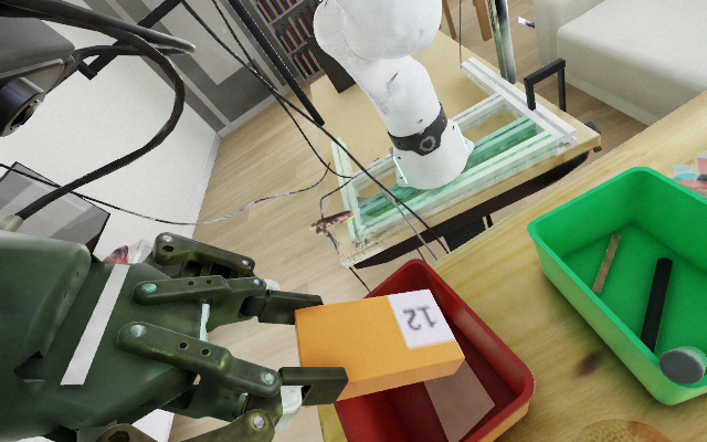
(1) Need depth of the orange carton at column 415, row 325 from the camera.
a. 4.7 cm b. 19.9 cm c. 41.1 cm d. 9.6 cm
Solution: b.
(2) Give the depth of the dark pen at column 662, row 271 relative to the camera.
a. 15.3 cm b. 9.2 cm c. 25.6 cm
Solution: c.
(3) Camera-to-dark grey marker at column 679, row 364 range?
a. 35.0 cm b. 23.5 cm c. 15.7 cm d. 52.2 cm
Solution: c.
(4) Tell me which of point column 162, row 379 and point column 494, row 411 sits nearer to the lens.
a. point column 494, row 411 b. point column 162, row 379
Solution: b.
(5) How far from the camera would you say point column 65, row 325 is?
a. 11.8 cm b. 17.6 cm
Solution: a.
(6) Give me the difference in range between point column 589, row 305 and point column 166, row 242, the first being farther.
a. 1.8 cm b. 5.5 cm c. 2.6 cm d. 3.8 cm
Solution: b.
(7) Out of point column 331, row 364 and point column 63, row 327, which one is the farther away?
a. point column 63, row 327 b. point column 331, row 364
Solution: b.
